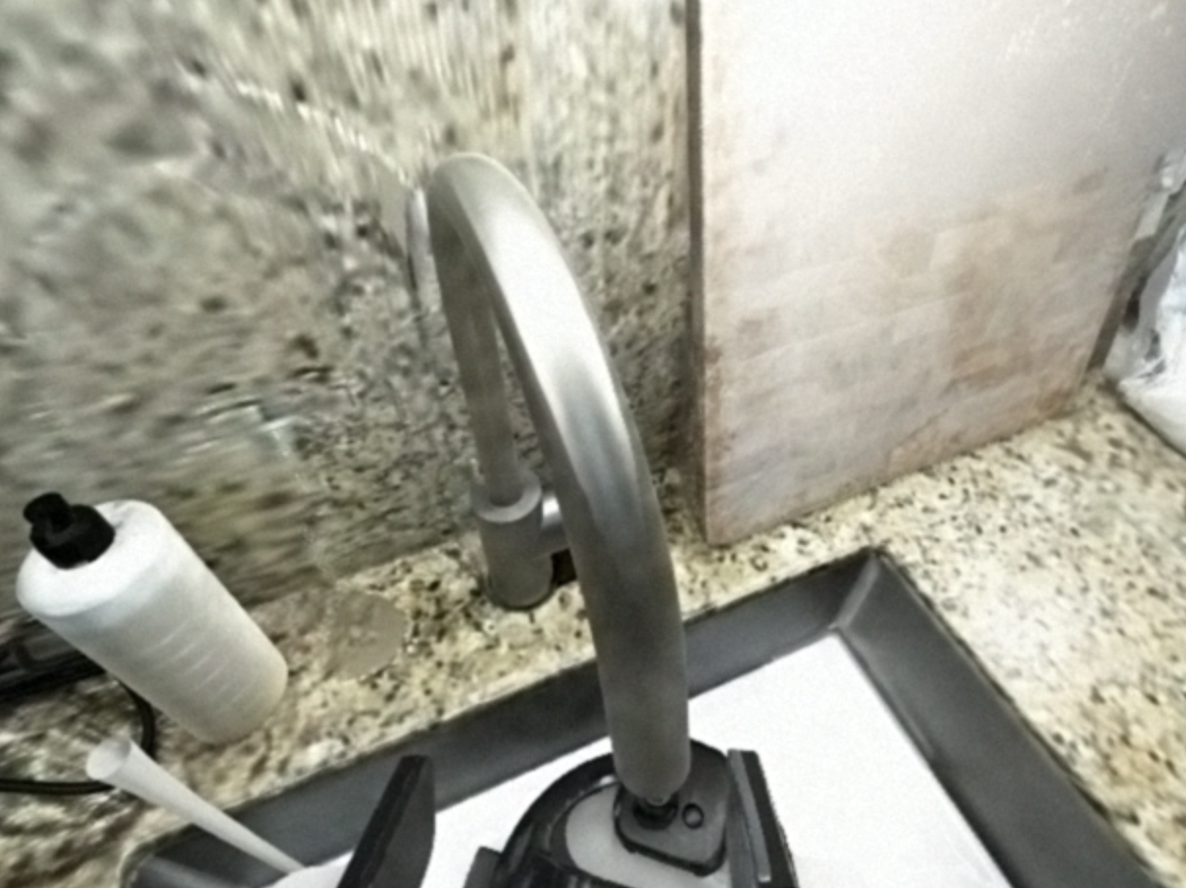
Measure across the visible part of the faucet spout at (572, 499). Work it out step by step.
True size ~ 17.8 cm
Opposite edges: (472, 153), (660, 798)
Size in pixels = sqrt((660 - 472)**2 + (798 - 153)**2) = 672 px
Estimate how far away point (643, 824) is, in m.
0.432
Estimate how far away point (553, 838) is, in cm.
43.1
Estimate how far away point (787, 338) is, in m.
0.397
